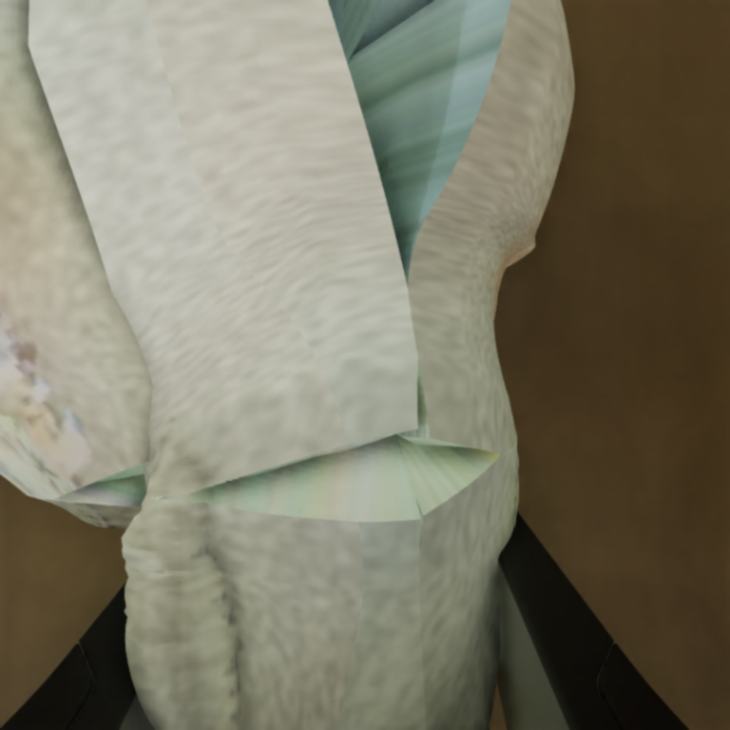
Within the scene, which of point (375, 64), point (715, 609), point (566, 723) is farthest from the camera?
point (715, 609)

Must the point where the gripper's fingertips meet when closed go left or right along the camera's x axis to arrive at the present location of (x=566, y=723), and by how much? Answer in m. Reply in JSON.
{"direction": "right", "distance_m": 0.027}

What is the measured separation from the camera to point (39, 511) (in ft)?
0.614

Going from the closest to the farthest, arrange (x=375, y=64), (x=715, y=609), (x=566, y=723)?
(x=566, y=723) < (x=375, y=64) < (x=715, y=609)

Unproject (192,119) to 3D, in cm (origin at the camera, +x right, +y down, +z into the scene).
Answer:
(-2.1, -3.0, 9.6)

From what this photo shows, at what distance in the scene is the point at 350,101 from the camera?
9.8 centimetres

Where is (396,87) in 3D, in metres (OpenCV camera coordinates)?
(0.005, -0.041, 0.117)

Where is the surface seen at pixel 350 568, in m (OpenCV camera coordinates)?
(-0.002, 0.026, 0.101)

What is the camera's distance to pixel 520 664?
110mm

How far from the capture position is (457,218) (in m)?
0.107

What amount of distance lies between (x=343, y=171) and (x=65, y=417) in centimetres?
4.7

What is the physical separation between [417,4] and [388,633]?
98 mm

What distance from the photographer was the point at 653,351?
0.628 feet

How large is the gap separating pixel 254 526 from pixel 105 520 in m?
0.023

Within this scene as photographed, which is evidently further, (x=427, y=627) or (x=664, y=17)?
(x=664, y=17)

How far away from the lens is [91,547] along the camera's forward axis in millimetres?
186

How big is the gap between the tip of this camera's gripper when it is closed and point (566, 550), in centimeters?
7.3

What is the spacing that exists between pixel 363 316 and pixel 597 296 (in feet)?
0.363

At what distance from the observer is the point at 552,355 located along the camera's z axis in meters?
0.191

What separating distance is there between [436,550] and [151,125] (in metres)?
0.066

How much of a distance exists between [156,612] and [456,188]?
2.58 inches

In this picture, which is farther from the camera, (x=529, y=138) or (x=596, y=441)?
(x=596, y=441)

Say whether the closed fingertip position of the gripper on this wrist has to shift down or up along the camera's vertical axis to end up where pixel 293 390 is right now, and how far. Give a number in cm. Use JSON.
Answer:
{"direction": "up", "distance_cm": 2.3}

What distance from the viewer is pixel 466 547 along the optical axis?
0.111 m

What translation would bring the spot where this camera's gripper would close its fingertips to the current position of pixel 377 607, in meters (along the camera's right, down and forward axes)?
(0.005, 0.006, -0.033)

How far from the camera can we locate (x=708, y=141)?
0.198 meters

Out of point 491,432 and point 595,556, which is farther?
point 595,556
